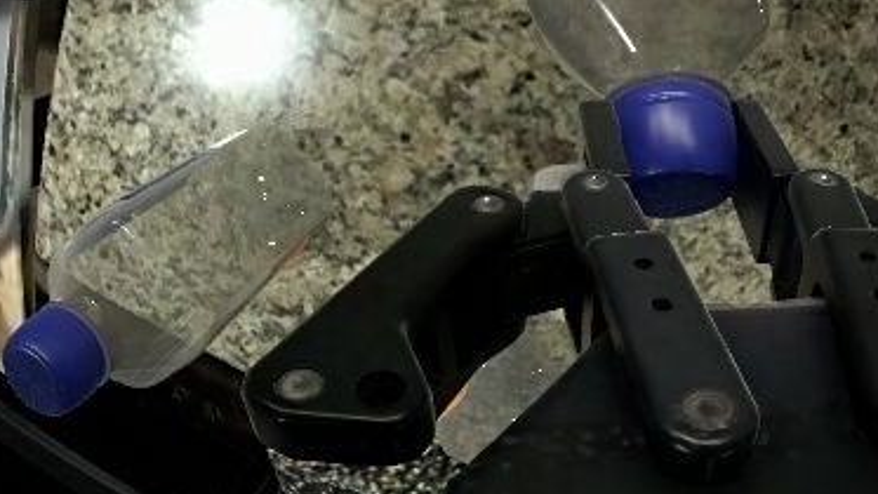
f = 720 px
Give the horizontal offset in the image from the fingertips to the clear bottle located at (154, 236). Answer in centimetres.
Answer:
Should be 15.7 centimetres to the left.
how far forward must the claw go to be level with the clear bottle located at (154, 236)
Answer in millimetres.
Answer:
Roughly 27 millimetres.
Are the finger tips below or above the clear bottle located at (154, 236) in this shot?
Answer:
In the shot, the finger tips are above the clear bottle located at (154, 236).
